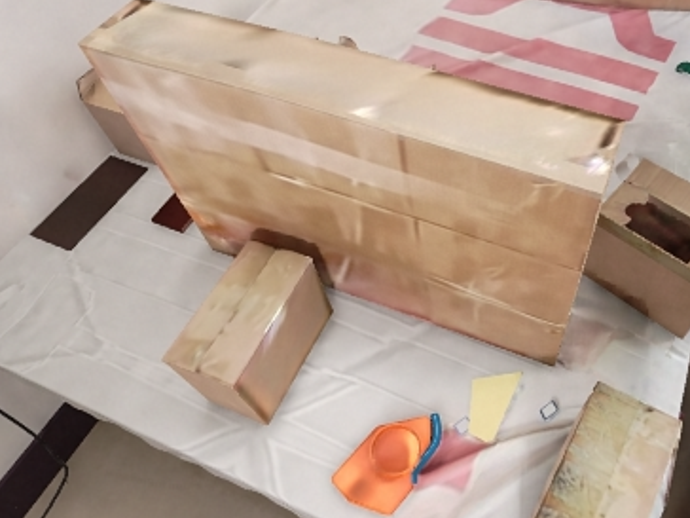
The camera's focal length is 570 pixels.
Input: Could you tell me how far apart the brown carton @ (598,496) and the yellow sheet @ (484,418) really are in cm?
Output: Approximately 23.7 cm
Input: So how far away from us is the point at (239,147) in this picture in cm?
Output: Approximately 76.3 cm
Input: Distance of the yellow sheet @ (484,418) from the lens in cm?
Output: Approximately 81.9 cm
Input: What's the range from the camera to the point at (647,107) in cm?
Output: Approximately 110.3 cm
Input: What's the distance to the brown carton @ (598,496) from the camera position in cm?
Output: Approximately 59.7 cm
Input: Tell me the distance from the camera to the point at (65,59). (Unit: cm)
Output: Approximately 113.3 cm
